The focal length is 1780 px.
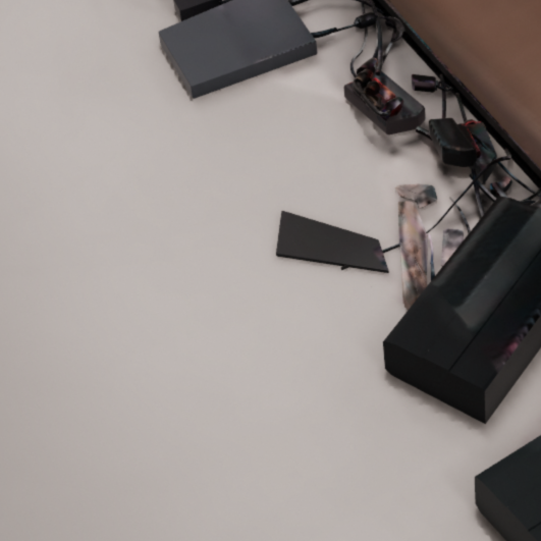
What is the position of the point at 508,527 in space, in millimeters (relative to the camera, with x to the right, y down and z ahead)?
(217, 234, 1616)

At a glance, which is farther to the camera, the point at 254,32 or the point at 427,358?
the point at 254,32

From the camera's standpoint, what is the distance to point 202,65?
2.193m

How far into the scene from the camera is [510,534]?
161.8 centimetres

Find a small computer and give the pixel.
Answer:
(237,53)

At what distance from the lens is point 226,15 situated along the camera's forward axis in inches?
89.25

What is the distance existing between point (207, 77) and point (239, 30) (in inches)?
4.06

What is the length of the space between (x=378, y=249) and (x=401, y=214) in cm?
6.2

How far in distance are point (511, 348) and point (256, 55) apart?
2.040 feet

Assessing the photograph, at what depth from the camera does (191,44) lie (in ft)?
7.312

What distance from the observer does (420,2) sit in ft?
7.409

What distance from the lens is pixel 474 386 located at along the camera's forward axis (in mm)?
1718

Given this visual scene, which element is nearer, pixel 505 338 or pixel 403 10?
pixel 505 338

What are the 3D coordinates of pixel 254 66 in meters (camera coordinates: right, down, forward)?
(-0.020, -0.251, 2.188)

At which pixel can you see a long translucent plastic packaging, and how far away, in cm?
[411,270], 190.9 cm

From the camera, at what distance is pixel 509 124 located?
2060 mm

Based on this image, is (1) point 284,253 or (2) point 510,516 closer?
(2) point 510,516

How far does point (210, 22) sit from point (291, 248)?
1.418 feet

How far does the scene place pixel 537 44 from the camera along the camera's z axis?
216.9 cm
